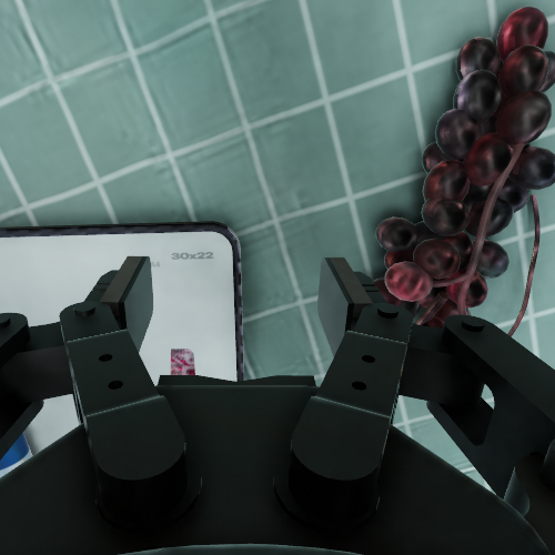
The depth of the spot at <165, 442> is 2.4 inches.
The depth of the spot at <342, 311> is 5.1 inches.
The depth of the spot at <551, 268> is 10.0 inches.
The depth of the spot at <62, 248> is 8.7 inches.
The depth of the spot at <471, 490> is 2.7 inches.
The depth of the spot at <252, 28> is 8.0 inches.
